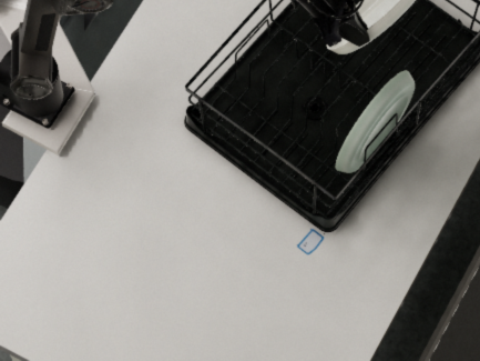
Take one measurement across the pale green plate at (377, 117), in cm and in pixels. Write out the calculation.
Actual span ≈ 17.7 cm
Opposite edges: (336, 169), (412, 78)
Apparent span = √((412 - 336)² + (169 - 78)²) = 119 px
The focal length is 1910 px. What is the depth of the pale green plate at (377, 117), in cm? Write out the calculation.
Distance from the camera = focal length × actual span / apparent span = 1910 × 17.7 / 119 = 284.1 cm
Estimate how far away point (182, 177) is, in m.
2.954
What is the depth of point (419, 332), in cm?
365.1
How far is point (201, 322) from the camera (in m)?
2.859
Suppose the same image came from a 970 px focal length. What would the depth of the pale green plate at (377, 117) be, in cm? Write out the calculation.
Distance from the camera = focal length × actual span / apparent span = 970 × 17.7 / 119 = 144.3 cm
